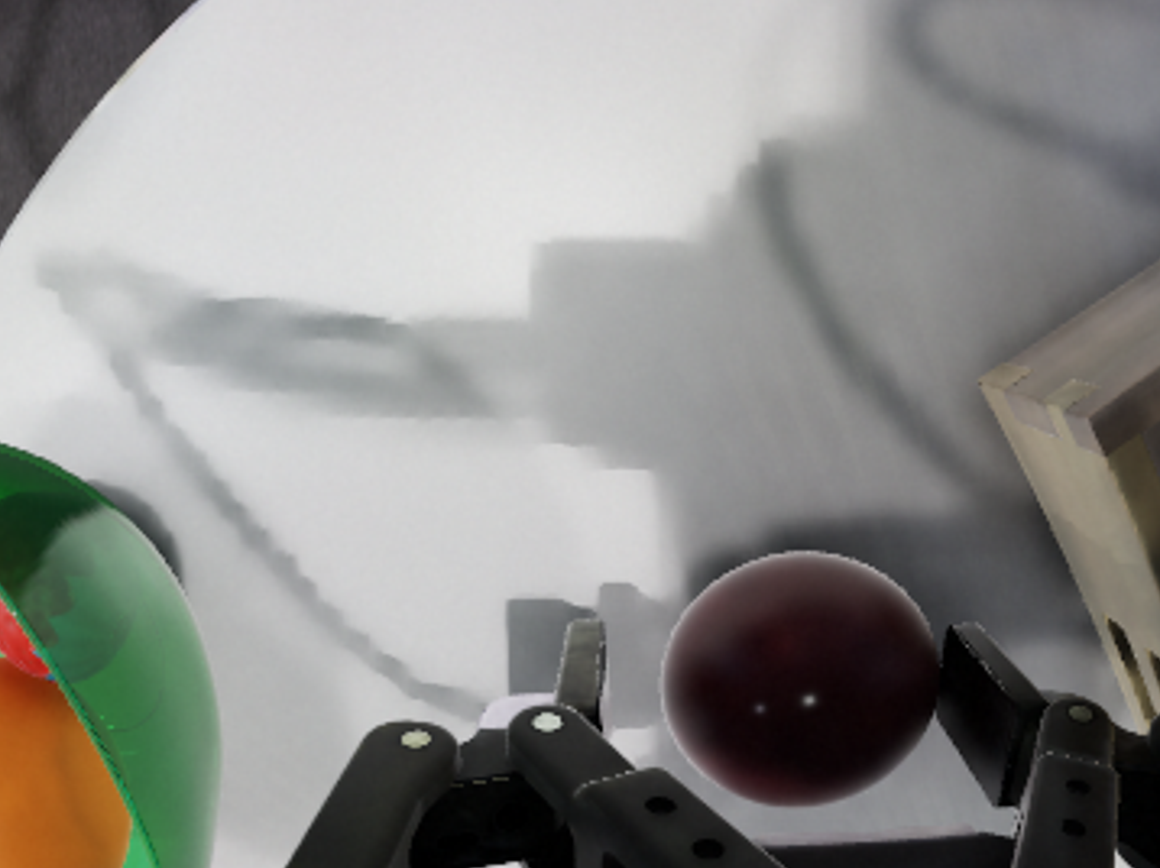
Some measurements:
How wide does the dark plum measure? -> Around 5.4 centimeters across.
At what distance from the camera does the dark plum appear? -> About 14.3 centimeters from the camera.
